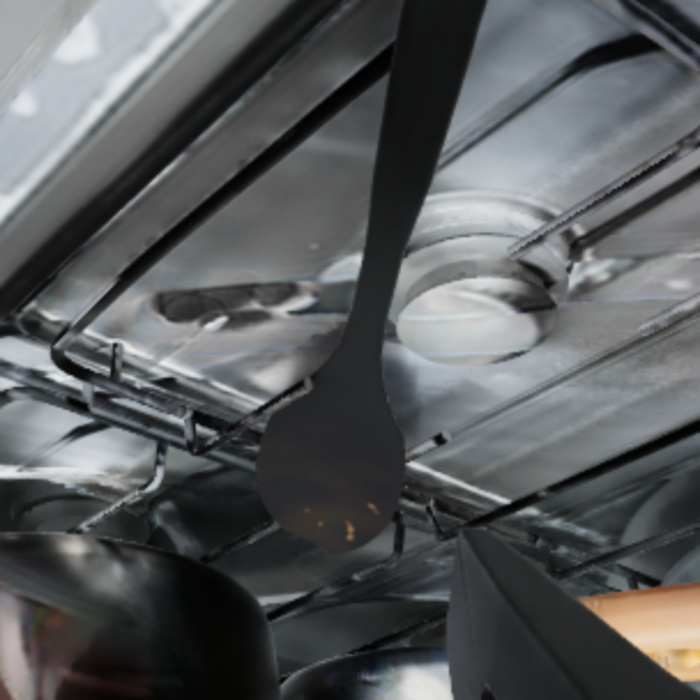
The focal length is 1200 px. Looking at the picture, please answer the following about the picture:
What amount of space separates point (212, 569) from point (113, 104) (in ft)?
0.82

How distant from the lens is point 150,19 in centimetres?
29.9

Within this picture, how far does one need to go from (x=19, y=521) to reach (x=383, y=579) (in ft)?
0.65

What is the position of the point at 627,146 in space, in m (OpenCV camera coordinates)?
(0.080, -0.060, 0.359)

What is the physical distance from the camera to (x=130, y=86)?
0.31 m

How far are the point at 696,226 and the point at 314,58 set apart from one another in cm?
14.5

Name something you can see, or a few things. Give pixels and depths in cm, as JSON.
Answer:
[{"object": "dark cooking utensil", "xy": [330, 477], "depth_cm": 45.2}]

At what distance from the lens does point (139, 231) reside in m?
0.38

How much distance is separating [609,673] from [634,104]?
28.4 centimetres

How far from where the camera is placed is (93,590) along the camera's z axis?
465 millimetres

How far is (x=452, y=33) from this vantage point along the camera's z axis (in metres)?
0.27

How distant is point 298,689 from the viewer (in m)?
0.63

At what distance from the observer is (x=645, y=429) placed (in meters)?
0.51

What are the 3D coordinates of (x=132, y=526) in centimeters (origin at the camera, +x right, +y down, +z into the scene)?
(-10.1, 8.2, 55.2)

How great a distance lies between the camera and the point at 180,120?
1.062 feet
